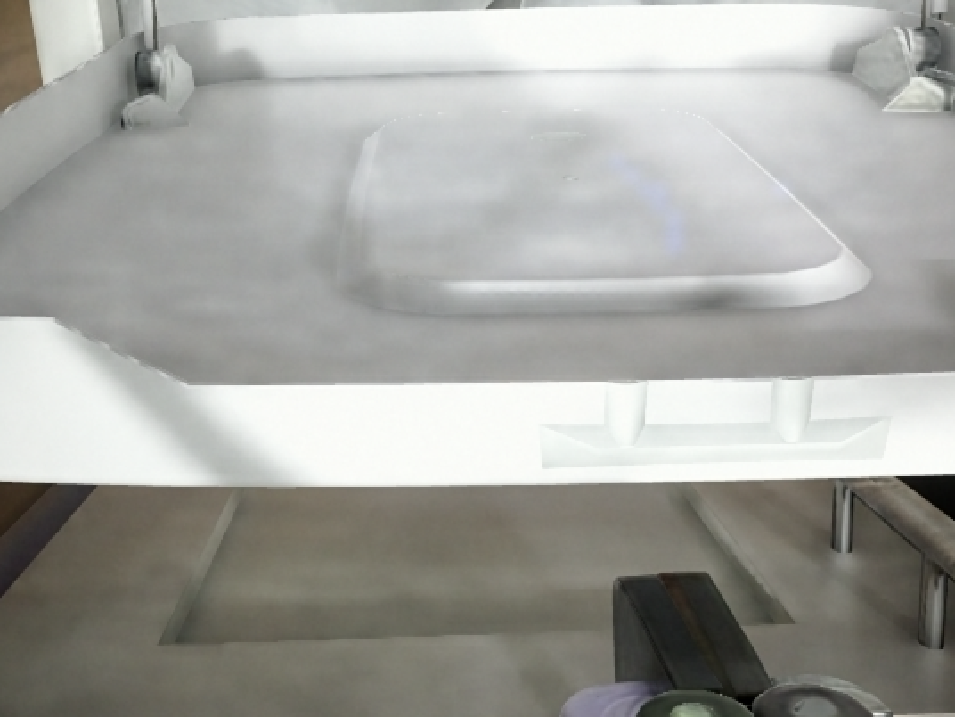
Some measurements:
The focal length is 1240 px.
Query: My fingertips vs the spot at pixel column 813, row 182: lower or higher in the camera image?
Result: Lower.
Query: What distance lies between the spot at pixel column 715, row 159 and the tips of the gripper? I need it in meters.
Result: About 0.18 meters.
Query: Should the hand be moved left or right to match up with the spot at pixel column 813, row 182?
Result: Right.
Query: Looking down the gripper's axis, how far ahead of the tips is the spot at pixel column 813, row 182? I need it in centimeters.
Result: About 16 centimeters.
